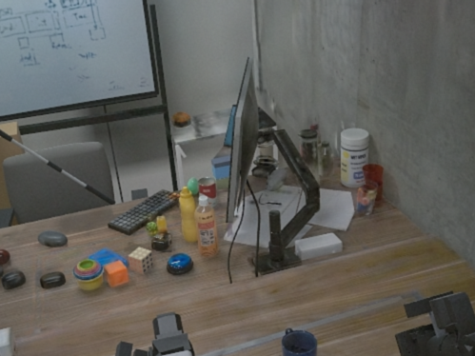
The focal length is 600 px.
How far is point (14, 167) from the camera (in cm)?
258.3
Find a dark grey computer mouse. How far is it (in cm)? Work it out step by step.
Location: (56, 240)
Edges: (38, 238), (67, 238)
Span in the image = 67 − 38 = 29 px
Actual span ≈ 10.4 cm
Distance from the camera = focal length × actual span / span in the image = 600 × 10.4 / 29 = 215.2 cm
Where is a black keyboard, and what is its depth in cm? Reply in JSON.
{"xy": [158, 203], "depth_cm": 227.4}
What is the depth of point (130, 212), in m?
2.22
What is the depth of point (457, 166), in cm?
180.8
